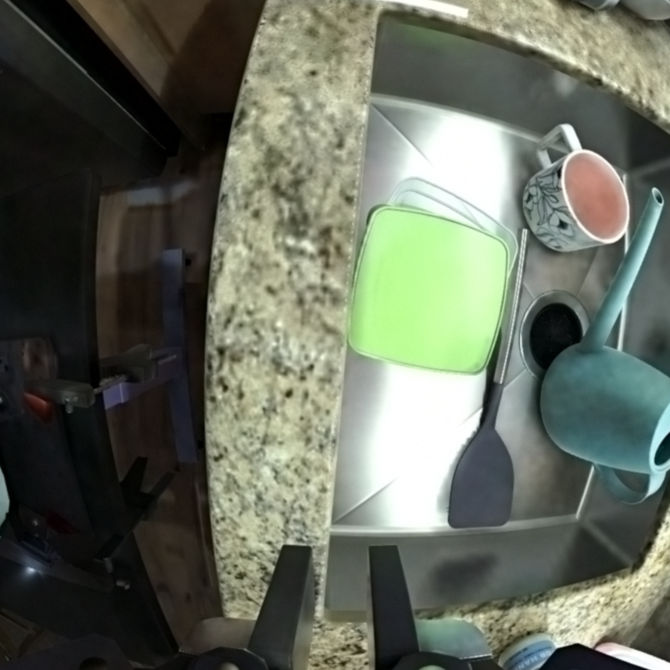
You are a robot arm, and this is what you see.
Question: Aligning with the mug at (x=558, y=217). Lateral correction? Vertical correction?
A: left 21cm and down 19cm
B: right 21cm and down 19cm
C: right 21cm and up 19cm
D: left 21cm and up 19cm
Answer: C

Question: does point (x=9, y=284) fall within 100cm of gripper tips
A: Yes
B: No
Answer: A

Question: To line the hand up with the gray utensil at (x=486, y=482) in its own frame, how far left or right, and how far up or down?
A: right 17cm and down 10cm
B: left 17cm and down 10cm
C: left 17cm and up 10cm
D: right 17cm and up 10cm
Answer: A

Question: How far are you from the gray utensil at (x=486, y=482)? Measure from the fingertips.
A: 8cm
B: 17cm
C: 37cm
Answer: C

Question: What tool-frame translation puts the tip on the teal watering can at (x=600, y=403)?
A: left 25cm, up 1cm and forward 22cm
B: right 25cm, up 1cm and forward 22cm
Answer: B

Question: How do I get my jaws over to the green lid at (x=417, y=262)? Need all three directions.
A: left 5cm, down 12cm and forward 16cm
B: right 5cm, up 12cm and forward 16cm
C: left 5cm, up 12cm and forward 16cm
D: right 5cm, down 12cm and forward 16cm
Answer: B

